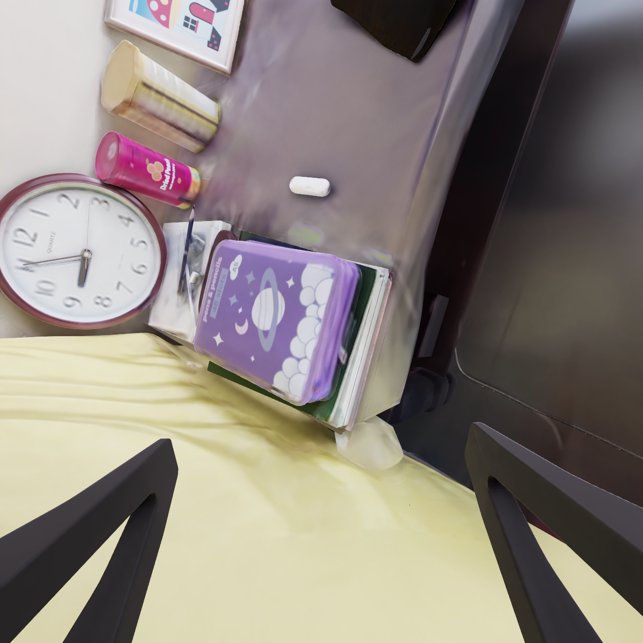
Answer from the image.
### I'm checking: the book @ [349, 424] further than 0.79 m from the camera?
no

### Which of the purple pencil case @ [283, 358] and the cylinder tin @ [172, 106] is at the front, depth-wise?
purple pencil case

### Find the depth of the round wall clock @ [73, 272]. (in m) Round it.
0.64

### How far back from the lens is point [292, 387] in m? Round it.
0.44

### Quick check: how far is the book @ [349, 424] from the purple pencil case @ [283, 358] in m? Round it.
0.13

